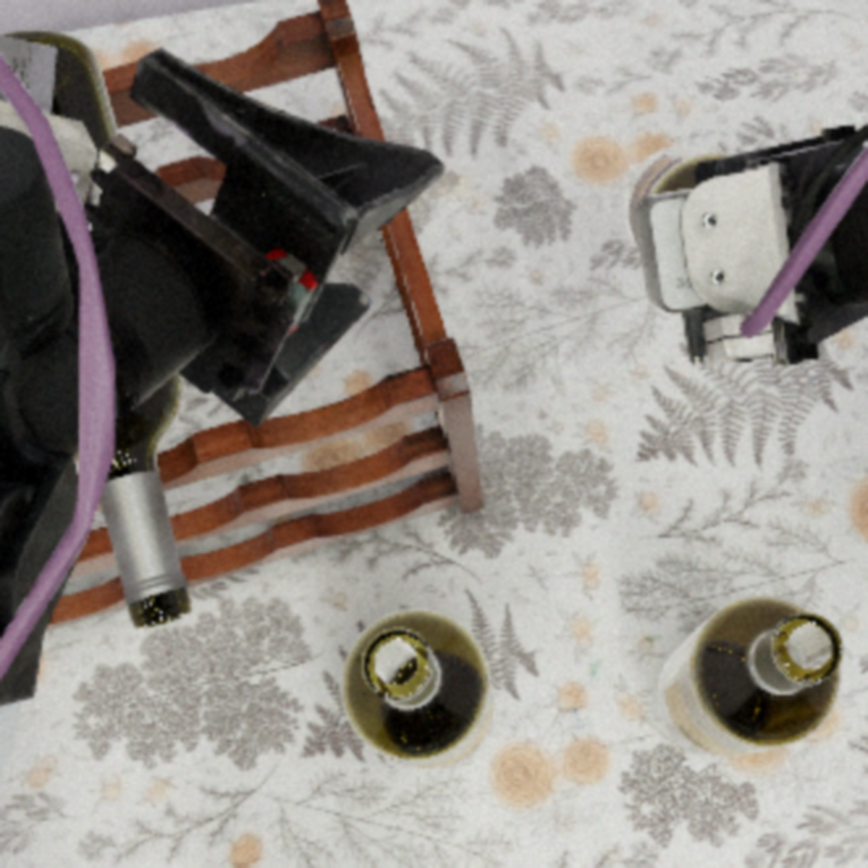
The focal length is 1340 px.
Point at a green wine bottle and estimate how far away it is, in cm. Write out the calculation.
Location: (439, 719)
Edge pixels: (418, 609), (418, 767)
Size in the image = 767 − 609 = 158 px
True size ≈ 7.8 cm
Depth = focal length × true size / size in the image = 1340 × 7.8 / 158 = 66.2 cm
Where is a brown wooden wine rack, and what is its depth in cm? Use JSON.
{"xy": [434, 449], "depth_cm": 74.4}
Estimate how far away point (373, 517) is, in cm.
86.6
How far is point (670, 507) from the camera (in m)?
0.887
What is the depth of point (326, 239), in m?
0.476
